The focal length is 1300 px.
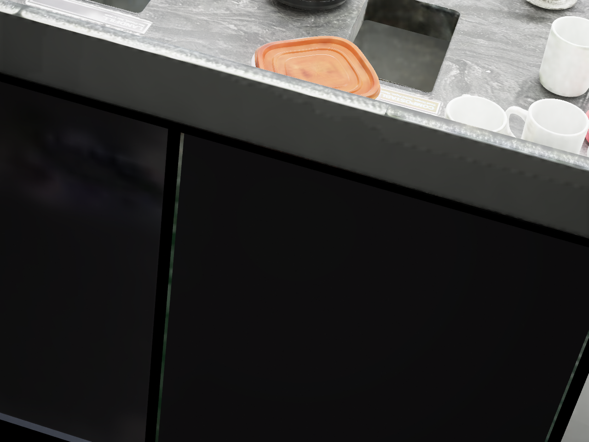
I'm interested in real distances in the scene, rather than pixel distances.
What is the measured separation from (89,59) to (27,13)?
0.329ft

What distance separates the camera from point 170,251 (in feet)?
6.20

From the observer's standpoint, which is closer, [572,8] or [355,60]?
[355,60]

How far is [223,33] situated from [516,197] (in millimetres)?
520

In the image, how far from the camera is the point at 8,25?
5.587ft

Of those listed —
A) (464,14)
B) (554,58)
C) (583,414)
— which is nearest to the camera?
(554,58)

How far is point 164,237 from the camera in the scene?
1874mm

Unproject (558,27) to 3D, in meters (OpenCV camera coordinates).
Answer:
(0.381, -0.280, 1.874)

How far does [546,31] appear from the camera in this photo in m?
2.01

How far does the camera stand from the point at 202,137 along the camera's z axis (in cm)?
172.2

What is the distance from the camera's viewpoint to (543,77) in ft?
6.18

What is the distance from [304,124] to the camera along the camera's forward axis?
1.67 meters

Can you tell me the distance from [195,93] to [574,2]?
0.72 m

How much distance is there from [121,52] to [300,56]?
0.843ft

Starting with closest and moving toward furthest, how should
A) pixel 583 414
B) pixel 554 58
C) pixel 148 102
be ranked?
pixel 148 102 → pixel 554 58 → pixel 583 414

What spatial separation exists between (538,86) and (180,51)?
54.9 cm

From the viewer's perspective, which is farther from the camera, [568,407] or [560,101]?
[568,407]

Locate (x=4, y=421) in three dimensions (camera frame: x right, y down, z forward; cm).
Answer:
(-50.5, 34.9, 226.1)

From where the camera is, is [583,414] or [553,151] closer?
[553,151]

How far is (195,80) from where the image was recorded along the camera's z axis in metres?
1.67

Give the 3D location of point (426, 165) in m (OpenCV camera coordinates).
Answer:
(0.168, -0.071, 1.652)

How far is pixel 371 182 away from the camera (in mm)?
1688

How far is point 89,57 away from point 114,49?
4.1 centimetres
